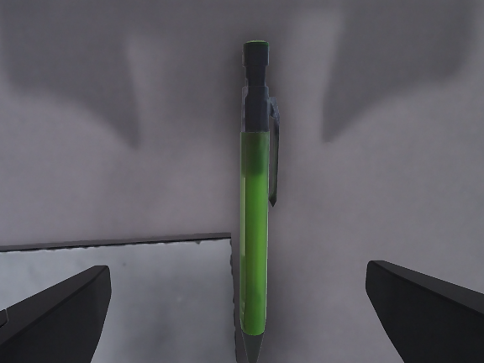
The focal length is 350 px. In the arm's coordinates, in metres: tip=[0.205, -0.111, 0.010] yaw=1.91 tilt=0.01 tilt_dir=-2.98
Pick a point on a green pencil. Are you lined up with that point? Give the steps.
Green pencil: pixel (250, 292)
Going straight down, the gripper lands at: (226, 220)
Gap right in the image ≈ 0.011 m
Gap up in the image ≈ -0.030 m
Image right, in the arm's axes = (cos(yaw), sin(yaw)) = (cos(1.91), sin(1.91)) = (-0.333, 0.943)
Image up, in the arm's axes = (-sin(yaw), cos(yaw)) = (-0.943, -0.333)
Move = gap right * image right + gap up * image up = 0.011 * (-0.333, 0.943) + (-0.030) * (-0.943, -0.333) = (0.025, 0.020) m
Goal = tip + move = (0.205, -0.111) + (0.025, 0.020) = (0.230, -0.091) m
Length of the move = sqrt(0.025^2 + 0.020^2) = 0.032 m
Lined up (within 0.02 m)? 0.032 >= 0.02, so no
